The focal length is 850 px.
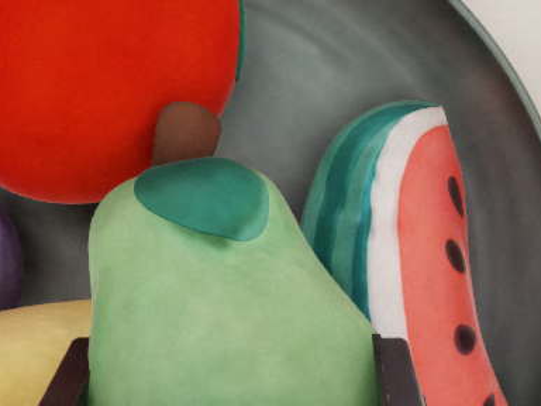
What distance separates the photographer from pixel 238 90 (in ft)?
0.838

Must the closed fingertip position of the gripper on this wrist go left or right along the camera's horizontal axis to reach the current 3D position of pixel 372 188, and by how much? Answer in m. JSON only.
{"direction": "right", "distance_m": 0.033}

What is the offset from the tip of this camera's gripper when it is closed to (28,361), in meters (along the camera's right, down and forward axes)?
(-0.052, 0.002, 0.024)

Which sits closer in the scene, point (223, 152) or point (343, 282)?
point (343, 282)

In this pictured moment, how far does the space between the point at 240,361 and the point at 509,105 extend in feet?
0.399

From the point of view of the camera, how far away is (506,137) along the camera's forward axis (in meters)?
0.239

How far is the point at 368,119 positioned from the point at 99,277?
0.098 metres

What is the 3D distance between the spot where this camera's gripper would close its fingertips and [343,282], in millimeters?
49

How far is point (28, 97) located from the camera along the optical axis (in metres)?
0.179

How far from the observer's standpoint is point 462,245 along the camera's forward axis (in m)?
0.233

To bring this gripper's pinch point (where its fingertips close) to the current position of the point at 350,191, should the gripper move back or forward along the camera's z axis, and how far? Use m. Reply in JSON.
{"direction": "forward", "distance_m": 0.047}

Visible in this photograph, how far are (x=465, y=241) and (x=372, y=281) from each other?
0.132 feet

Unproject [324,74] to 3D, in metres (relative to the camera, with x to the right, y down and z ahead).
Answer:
(0.016, -0.039, 0.253)

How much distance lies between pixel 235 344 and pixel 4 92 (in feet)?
0.247

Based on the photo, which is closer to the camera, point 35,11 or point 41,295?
point 35,11

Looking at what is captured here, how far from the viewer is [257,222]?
0.171m

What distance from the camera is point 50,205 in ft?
0.879

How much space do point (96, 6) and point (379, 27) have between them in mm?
96

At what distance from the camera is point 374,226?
8.58 inches

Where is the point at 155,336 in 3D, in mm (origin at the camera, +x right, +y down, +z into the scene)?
(-20, 23, 149)

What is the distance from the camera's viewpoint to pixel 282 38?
25.1cm

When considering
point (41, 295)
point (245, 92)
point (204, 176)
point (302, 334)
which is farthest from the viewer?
point (41, 295)

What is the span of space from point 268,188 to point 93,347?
49 mm

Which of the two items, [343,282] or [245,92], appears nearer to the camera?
[343,282]

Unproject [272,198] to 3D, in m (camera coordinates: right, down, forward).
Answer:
(0.000, -0.001, 0.179)

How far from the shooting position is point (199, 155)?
0.184 meters

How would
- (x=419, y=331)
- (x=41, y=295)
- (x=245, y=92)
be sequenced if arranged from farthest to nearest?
(x=41, y=295)
(x=245, y=92)
(x=419, y=331)
